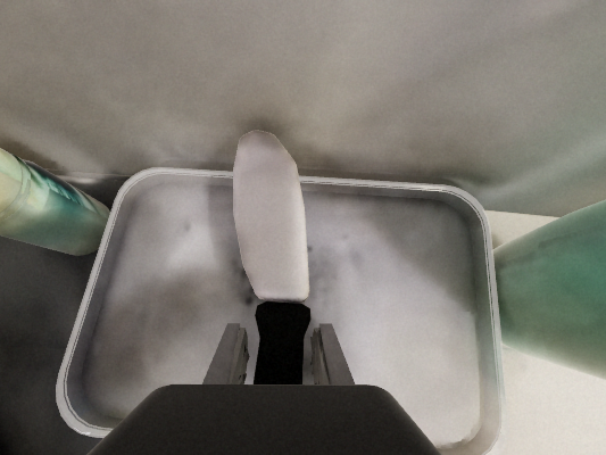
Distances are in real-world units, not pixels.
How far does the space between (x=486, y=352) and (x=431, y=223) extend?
0.196 feet

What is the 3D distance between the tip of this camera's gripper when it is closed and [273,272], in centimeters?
2.5

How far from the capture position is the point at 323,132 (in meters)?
0.126

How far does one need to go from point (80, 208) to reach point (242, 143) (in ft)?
0.310

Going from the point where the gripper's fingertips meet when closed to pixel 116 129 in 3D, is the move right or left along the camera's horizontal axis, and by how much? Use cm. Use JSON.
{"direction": "left", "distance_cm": 7.9}

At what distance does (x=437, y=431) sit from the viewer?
0.125 meters

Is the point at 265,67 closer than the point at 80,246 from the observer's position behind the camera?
Yes

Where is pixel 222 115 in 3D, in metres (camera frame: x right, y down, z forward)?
(-0.033, -0.046, 0.118)

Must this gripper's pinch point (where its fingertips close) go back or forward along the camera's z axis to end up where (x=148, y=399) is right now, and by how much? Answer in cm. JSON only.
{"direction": "back", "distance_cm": 7.8}

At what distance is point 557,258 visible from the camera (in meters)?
0.106

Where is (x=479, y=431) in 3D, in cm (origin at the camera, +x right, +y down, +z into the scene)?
(7.1, 8.3, 12.5)

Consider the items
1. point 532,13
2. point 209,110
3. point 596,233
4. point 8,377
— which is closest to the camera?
point 532,13

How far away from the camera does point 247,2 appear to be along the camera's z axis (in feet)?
0.243

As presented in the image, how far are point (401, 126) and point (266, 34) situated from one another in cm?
6.3

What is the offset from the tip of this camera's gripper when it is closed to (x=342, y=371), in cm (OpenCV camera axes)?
(1.9, -0.2, -2.1)

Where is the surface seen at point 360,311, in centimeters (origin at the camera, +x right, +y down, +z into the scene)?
(2.7, 3.9, 14.2)

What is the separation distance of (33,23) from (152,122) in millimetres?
48

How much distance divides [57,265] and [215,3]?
0.168 meters

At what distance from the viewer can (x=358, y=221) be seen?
14.8 centimetres

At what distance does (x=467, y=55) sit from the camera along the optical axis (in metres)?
0.086

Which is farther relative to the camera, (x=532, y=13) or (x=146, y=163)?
(x=146, y=163)

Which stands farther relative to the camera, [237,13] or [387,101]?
[387,101]

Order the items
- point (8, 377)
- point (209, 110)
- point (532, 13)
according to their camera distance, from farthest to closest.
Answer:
point (8, 377)
point (209, 110)
point (532, 13)

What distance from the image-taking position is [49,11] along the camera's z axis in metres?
0.078

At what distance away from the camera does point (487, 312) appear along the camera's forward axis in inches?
5.30

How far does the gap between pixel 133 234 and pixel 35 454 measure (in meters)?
0.119

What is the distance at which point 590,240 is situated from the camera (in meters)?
0.097
